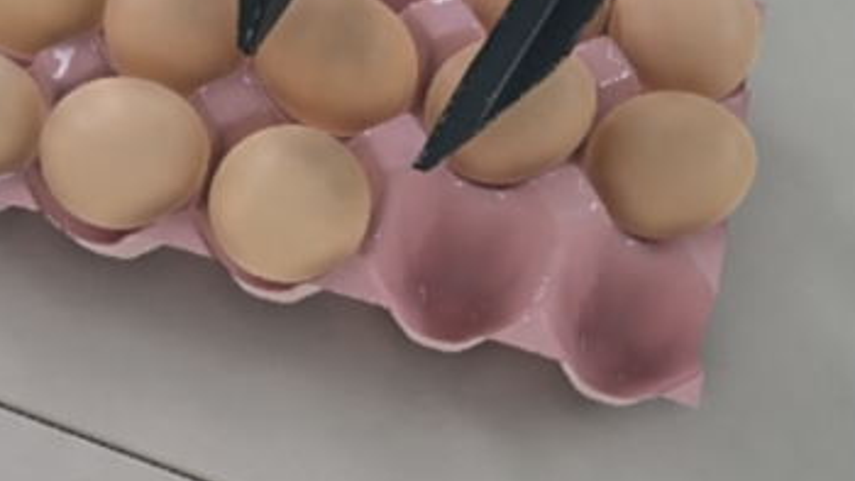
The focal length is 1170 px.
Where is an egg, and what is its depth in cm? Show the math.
Location: (269, 216)
Edge pixels: (217, 239), (361, 168)
Size in pixels = √((361 - 217)² + (239 - 168)²) = 161 px
Actual size ≈ 4.2 cm
Depth = focal length · actual size / size in pixels = 1170 · 4.2 / 161 = 30.5 cm
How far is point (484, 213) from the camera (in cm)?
33.2
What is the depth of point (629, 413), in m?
0.336
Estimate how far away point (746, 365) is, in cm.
34.6
